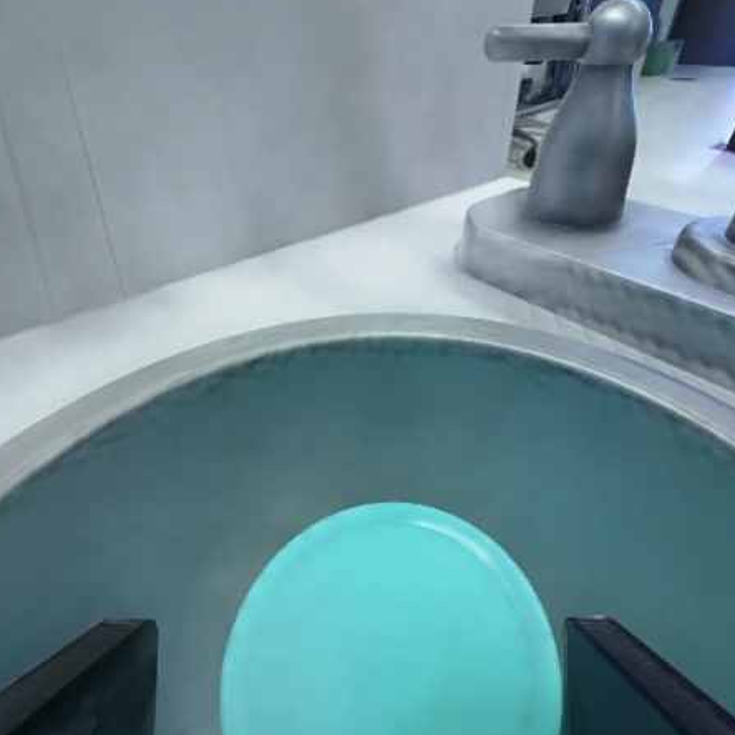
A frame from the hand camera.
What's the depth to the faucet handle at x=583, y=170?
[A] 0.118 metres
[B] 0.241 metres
[A] 0.118 metres
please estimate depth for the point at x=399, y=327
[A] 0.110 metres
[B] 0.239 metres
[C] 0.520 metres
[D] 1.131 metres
[A] 0.110 metres
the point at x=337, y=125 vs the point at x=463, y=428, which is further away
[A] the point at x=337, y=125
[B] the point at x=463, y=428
[A] the point at x=337, y=125
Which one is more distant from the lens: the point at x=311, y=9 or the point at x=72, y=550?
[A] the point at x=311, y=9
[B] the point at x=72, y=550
[A] the point at x=311, y=9
